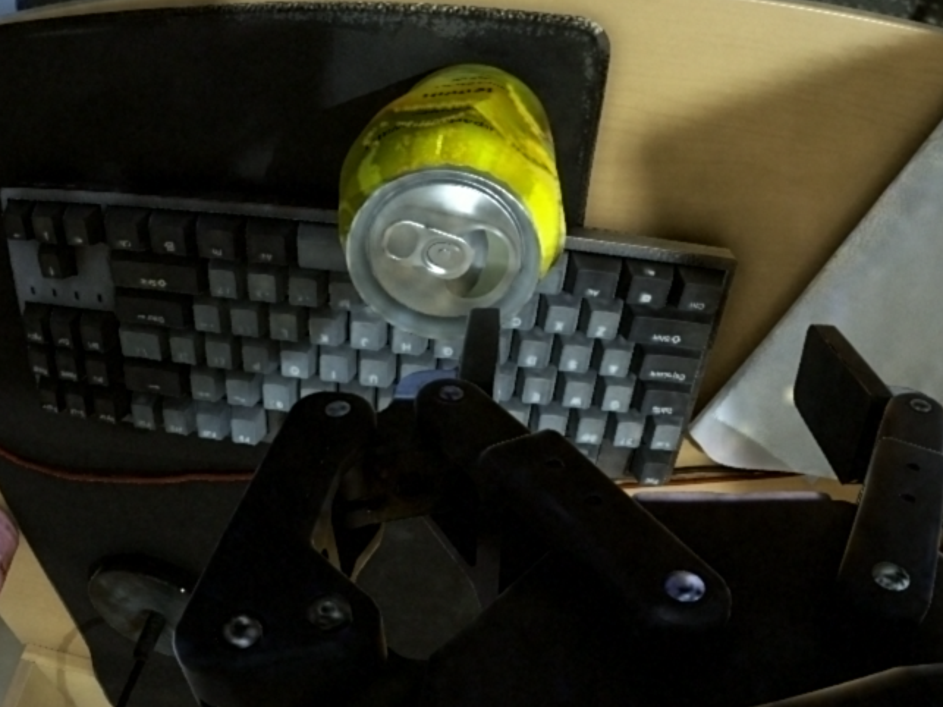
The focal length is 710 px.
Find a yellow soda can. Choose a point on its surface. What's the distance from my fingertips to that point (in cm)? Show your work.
Where the fingertips would meet: pixel (651, 334), depth ≈ 17.3 cm
Yellow soda can: pixel (470, 165), depth ≈ 18.2 cm
Forward = object depth - fingertip depth = 18.2 - 17.3 = 0.9 cm
Right of the fingertips ≈ -4.5 cm
Down from the fingertips ≈ -4.4 cm
Total distance = √(forward² + right² + down²) = √(0.9² + (-4.5)² + (-4.4)²) = 6.4 cm
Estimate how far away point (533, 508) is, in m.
0.09
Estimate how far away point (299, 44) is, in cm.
26.8
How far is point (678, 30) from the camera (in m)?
0.27
